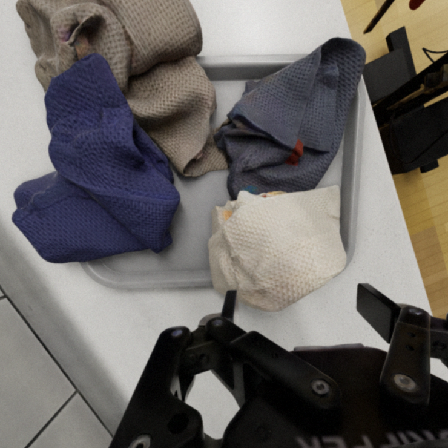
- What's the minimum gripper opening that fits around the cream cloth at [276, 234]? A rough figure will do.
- 17cm.
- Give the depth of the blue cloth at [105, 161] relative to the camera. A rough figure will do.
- 24cm.
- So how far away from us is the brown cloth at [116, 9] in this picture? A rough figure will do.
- 21cm.
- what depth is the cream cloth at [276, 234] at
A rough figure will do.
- 24cm.
